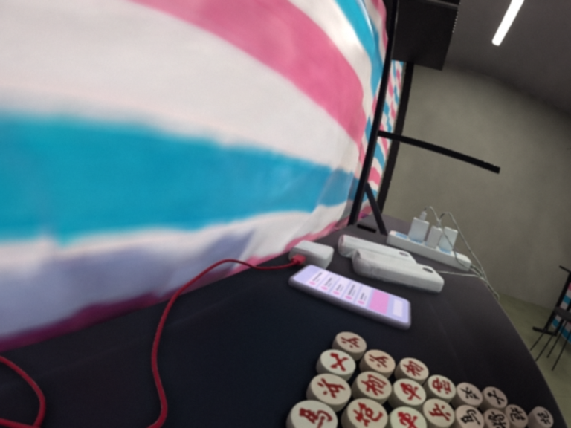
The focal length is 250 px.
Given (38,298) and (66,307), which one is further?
(66,307)

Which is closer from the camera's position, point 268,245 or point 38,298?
point 38,298

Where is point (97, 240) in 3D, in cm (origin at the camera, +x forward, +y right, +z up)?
(12.0, -11.1, -1.6)

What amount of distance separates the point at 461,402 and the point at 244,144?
247 mm

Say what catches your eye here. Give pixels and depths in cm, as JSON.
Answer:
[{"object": "xiangqi adviser", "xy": [345, 362], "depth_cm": 15.1}, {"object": "red charging cable", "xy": [163, 410], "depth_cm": 8.7}, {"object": "red soldier", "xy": [383, 362], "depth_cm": 15.6}, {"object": "phone", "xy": [358, 303], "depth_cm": 24.7}, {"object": "black soldier", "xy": [462, 394], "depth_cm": 11.8}, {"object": "white power bank", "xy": [365, 267], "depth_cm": 34.1}]

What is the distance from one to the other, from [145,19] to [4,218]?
4.38 inches

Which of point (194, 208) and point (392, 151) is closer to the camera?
point (194, 208)

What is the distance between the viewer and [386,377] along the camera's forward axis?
14.7cm

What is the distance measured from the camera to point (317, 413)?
0.105m

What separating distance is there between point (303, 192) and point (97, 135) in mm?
275

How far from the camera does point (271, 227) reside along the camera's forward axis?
317 mm

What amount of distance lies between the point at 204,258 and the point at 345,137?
0.835ft

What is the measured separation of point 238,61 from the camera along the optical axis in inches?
4.87

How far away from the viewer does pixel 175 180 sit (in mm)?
141

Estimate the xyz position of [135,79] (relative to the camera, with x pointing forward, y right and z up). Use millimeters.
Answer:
(82, -62, 56)

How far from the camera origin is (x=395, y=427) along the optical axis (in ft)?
0.315

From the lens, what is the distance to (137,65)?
0.080 metres

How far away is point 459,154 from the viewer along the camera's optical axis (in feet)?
1.939
